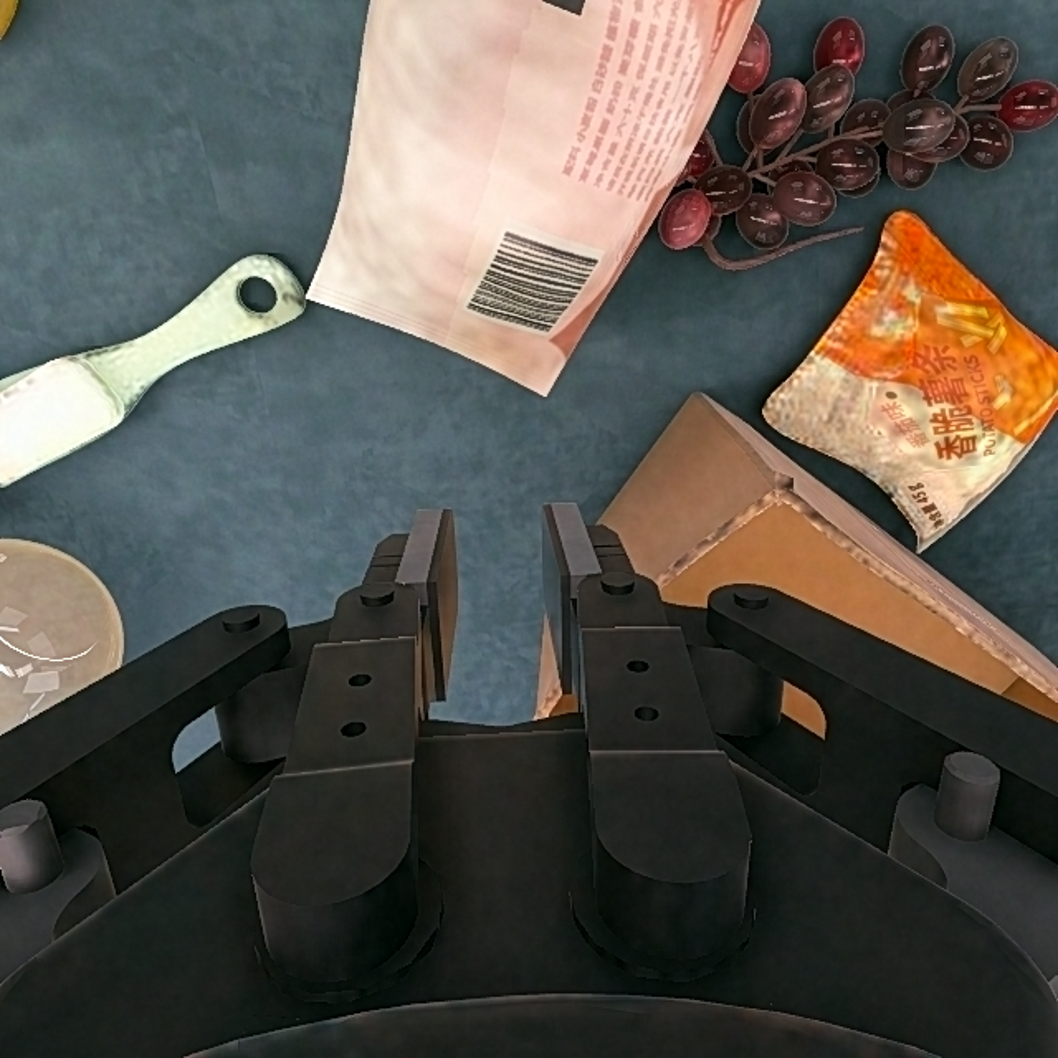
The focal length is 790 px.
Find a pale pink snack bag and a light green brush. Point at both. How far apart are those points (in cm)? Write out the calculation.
Pale pink snack bag: pixel (506, 136), depth ≈ 21.4 cm
Light green brush: pixel (50, 424), depth ≈ 31.9 cm
Gap across the image ≈ 19.7 cm
Depth gap = 31.9 − 21.4 = 10.5 cm
Total distance = √(gap across the image² + depth gap²) = √(19.7² + 10.5²) = 22.3 cm
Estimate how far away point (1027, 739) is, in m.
0.082
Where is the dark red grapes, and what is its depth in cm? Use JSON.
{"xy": [696, 212], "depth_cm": 29.1}
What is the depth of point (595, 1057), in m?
0.027
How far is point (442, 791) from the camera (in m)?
0.079
